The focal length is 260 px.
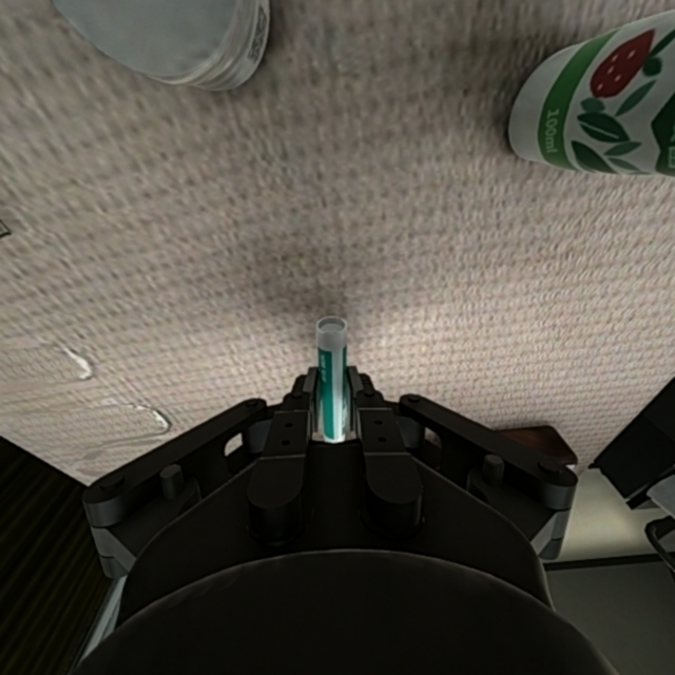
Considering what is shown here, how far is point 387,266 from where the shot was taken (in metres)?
0.152

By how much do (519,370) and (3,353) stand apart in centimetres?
38.5

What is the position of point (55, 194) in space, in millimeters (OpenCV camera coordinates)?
(-135, -69, 124)

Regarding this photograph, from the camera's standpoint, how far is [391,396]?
226 millimetres

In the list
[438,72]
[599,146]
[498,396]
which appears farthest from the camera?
[498,396]

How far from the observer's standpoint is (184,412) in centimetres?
22.9

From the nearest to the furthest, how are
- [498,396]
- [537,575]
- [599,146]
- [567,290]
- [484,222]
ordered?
1. [537,575]
2. [599,146]
3. [484,222]
4. [567,290]
5. [498,396]

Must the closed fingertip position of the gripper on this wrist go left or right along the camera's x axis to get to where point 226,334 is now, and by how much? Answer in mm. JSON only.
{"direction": "left", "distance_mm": 74}

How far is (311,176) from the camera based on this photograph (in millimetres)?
123

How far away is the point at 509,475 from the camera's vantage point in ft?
0.241

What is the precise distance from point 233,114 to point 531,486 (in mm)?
169

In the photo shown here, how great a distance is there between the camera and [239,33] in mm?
68

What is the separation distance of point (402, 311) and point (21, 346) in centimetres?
26.2

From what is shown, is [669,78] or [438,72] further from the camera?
[438,72]

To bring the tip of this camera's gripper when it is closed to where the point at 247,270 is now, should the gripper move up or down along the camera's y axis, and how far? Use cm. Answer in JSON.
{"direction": "up", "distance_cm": 6.8}

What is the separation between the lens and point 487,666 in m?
0.019

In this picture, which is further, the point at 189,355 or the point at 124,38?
the point at 189,355

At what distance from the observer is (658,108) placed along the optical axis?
0.205ft

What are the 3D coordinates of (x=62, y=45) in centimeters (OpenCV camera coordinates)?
(-10.1, -10.8, 9.5)

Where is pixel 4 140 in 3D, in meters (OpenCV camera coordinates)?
(-0.143, -0.085, 0.111)

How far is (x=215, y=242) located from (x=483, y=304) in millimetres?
168

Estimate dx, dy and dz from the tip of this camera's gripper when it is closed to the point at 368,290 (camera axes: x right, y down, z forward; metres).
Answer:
(0.022, -0.058, 0.008)

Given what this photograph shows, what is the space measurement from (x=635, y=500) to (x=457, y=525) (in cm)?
59.2

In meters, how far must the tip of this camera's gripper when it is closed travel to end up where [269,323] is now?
0.061

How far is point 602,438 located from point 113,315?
467 millimetres

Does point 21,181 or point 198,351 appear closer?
point 21,181

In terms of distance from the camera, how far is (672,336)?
0.195 metres
